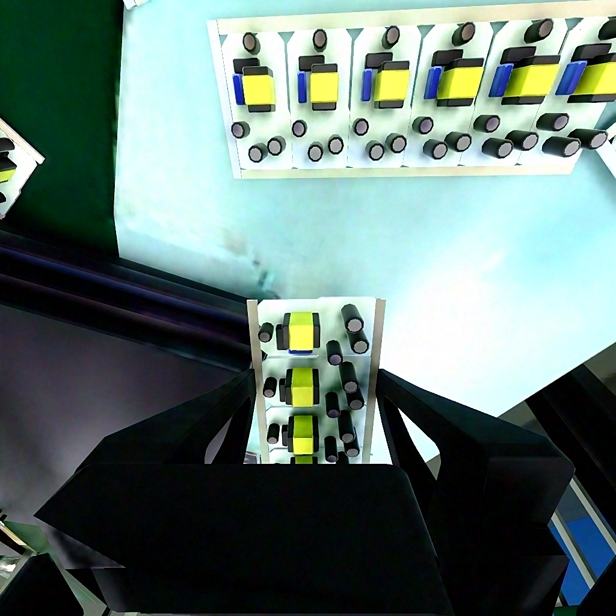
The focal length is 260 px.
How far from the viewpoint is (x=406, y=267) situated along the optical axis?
0.184 m

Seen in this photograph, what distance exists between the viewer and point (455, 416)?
7.4cm

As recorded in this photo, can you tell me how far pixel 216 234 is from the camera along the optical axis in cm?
17.7

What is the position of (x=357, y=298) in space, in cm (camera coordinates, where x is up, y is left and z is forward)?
(0.4, -2.2, 11.9)

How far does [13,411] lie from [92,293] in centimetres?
15.7

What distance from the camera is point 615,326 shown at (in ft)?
0.670

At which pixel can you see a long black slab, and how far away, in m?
(72,292), 0.160 m

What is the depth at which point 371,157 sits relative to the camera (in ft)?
0.428

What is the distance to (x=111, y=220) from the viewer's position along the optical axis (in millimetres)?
176

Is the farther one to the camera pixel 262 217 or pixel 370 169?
pixel 262 217

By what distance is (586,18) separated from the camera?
4.29 inches

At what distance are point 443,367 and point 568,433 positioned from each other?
1.432 ft

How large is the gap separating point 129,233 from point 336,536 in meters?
0.206

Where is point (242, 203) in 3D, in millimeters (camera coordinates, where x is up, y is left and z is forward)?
(65, 40, 164)

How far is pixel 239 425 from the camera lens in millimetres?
116

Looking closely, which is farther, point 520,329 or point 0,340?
point 520,329

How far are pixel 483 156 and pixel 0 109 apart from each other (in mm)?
259

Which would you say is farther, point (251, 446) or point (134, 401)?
point (251, 446)

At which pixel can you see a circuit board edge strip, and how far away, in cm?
(375,362), 13.1 cm

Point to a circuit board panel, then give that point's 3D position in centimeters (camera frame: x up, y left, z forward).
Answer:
(566, 93), at (9.6, -11.6, 11.8)

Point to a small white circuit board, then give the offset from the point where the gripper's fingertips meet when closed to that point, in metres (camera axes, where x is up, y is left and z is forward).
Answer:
[291, 378], offset (0.003, 0.012, -0.012)
